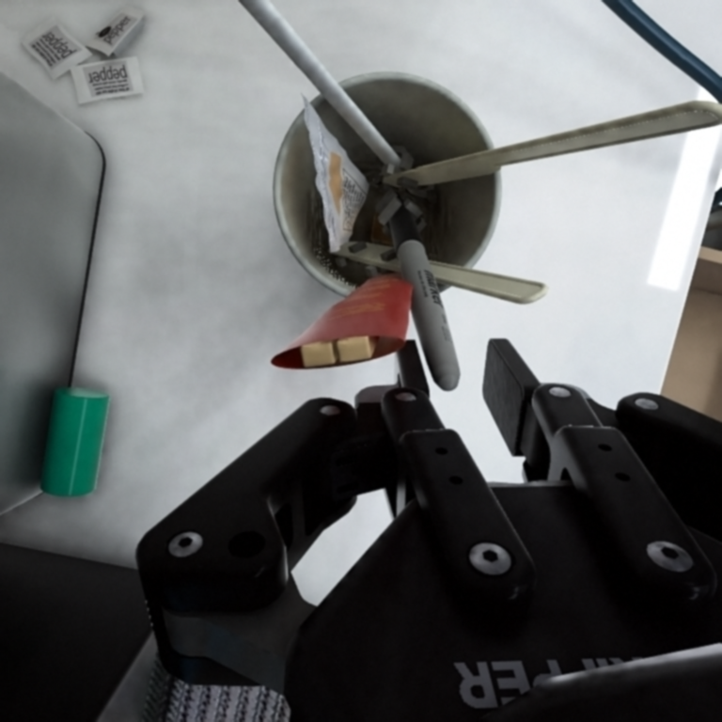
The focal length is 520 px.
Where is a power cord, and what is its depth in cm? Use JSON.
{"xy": [628, 11], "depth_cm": 25.3}
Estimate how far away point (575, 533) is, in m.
0.088
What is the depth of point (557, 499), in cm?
9.6
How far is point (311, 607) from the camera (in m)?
0.082
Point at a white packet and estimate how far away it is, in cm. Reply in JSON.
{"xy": [337, 194], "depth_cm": 21.8}
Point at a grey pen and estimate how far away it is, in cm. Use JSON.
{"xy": [420, 309], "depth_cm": 17.6}
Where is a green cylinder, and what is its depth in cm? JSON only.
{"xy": [81, 424], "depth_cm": 29.3}
